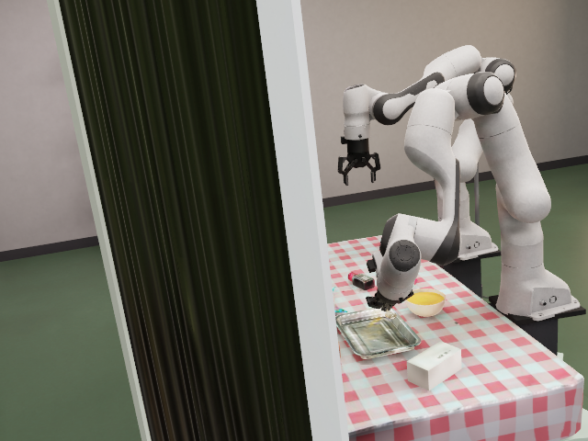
does the bowl at pixel [429, 304] exceed 2.1 m in distance from the camera
Answer yes or no.
No.

what is distance of the spot at [356, 93] to the camera
Answer in a sentence.
From the lens, the spot at [356, 93] is about 1.94 m away.

Determine whether the white box at pixel [436, 360] is positioned at a distance of less than 2.7 m from the camera. Answer yes or no.
Yes.

Estimate how far from the lens the spot at [446, 72] is. Answer in a sentence.
From the lens, the spot at [446, 72] is about 1.93 m away.

Depth reading at the spot at [506, 159]? Answer in a sentence.
The spot at [506, 159] lies at roughly 1.52 m from the camera.

How far away does the spot at [500, 202] sit from the point where this was shot? Answer in a sentence.
The spot at [500, 202] has a depth from the camera of 1.63 m.

Between the spot at [494, 167] and the spot at [389, 248], what's closest to the camera? Answer in a sentence.
From the camera's viewpoint, the closer of the spot at [494, 167] and the spot at [389, 248] is the spot at [389, 248].

Give me the range from the camera to the spot at [510, 108]. Answer in a sentence.
The spot at [510, 108] has a depth from the camera of 1.50 m.

